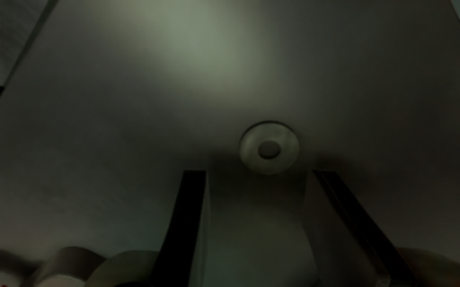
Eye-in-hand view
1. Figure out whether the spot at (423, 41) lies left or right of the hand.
right
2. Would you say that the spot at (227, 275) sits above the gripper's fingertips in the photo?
no
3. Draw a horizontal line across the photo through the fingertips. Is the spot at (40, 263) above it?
no
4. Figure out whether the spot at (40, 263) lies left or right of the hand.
left
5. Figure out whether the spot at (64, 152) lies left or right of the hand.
left
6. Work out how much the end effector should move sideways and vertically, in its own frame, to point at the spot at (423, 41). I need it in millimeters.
41 mm right, then 43 mm up
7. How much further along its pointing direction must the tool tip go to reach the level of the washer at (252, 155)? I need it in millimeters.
8 mm
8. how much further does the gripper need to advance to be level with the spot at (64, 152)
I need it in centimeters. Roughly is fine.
1 cm
